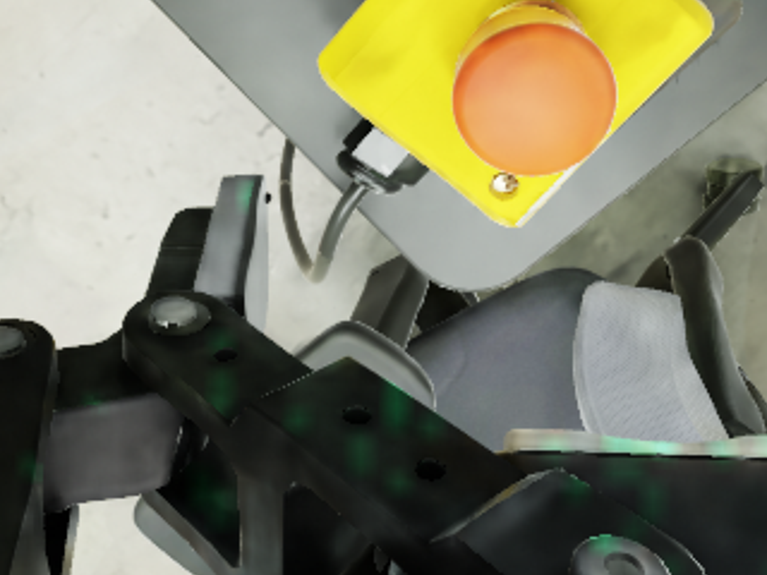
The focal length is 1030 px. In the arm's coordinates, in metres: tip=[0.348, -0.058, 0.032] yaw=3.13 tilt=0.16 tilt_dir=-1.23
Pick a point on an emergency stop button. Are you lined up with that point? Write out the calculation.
Emergency stop button: pixel (538, 99)
Going straight down, the gripper lands at: (494, 103)
Offset right in the picture ≈ 0.010 m
Offset up in the picture ≈ 0.001 m
Picture right, in the arm's axes = (cos(yaw), sin(yaw)) = (cos(3.13), sin(3.13)) = (-1.000, 0.012)
Picture up, in the arm's axes = (-sin(yaw), cos(yaw)) = (-0.012, -1.000)
Move = offset right × picture right + offset up × picture up = 0.010 × (-1.000, 0.012) + 0.001 × (-0.012, -1.000) = (-0.010, -0.001) m
Goal = tip + move = (0.348, -0.058) + (-0.010, -0.001) = (0.338, -0.059) m
Length of the move = √((-0.010)² + (-0.001)²) = 0.010 m
Lined up (within 0.02 m)? 0.010 < 0.02, so yes
